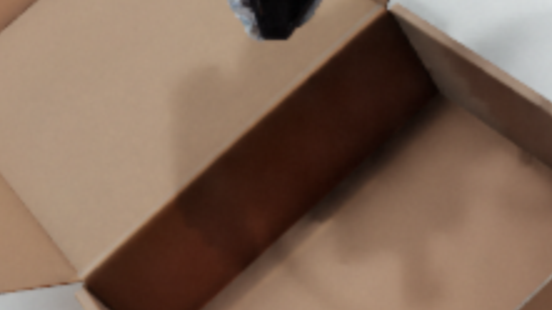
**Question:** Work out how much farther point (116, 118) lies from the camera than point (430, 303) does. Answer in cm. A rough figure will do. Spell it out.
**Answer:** Nine centimetres.

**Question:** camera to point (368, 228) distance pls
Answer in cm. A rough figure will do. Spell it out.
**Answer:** Sixty-two centimetres.

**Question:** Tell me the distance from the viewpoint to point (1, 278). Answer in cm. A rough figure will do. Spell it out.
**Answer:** Sixty centimetres.

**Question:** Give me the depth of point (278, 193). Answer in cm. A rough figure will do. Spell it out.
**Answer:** Sixty-four centimetres.

